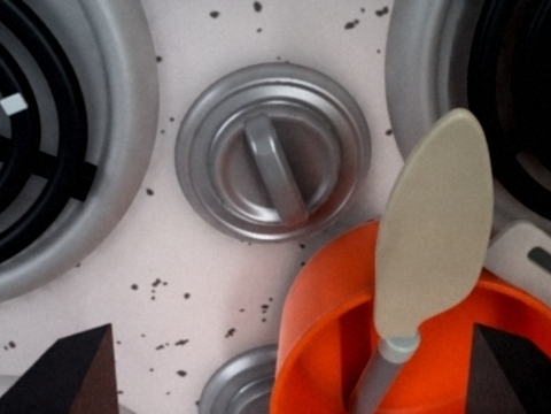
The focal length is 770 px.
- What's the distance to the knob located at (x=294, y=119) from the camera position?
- About 20 cm from the camera.
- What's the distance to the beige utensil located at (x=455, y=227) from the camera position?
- About 16 cm from the camera.
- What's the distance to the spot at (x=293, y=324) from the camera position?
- About 21 cm from the camera.
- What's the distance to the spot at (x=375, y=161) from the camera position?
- About 22 cm from the camera.
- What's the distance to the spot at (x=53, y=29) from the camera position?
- About 19 cm from the camera.
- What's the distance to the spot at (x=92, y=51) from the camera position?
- About 20 cm from the camera.
